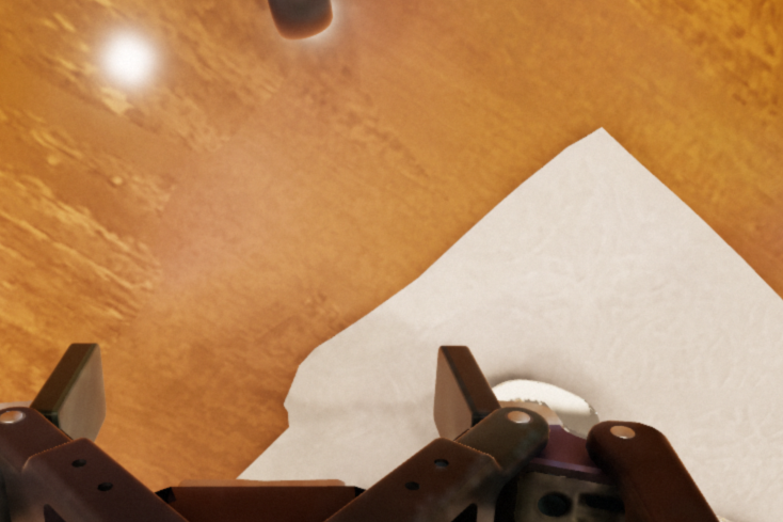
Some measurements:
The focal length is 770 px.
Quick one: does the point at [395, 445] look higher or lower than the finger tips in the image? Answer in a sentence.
The point at [395, 445] is lower in the image.
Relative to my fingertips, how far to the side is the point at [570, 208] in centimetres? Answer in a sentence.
The side offset from the fingertips to the point at [570, 208] works out to 11cm to the right.
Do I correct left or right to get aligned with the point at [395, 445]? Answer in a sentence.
Horizontally, the point at [395, 445] is offset from the gripper to the right.
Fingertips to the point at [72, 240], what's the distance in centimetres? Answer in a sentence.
The straight-line distance between the gripper tips and the point at [72, 240] is 12cm.
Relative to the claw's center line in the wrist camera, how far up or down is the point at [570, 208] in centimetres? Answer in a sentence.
Measured in the wrist cam image, the point at [570, 208]'s vertical distance from the end effector's aim line is 2cm up.
